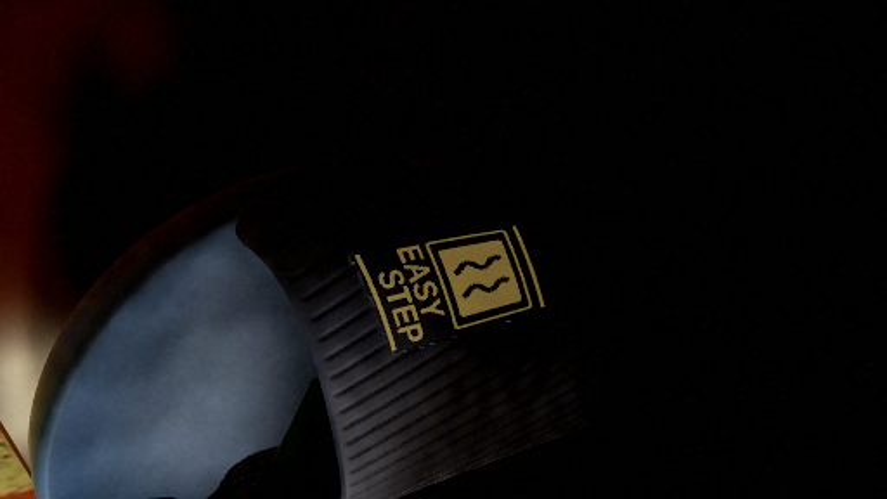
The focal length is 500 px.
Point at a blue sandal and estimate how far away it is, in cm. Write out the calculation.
Pixel: (158, 395)
Opposite edges: (41, 371), (602, 295)
Size in pixels = √((602 - 41)² + (371 - 295)²) = 566 px
True size ≈ 14.3 cm
Depth = focal length × true size / size in pixels = 500 × 14.3 / 566 = 12.6 cm
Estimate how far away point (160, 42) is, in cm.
14.0
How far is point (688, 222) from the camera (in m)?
0.367
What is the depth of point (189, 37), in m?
0.144
